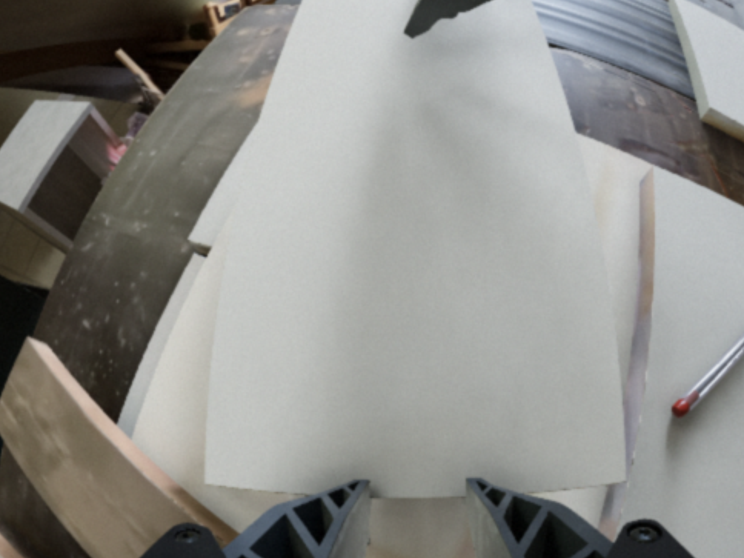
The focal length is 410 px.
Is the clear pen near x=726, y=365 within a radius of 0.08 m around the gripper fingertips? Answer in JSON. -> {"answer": false}
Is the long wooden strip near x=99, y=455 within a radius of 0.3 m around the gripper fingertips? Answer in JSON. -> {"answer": true}
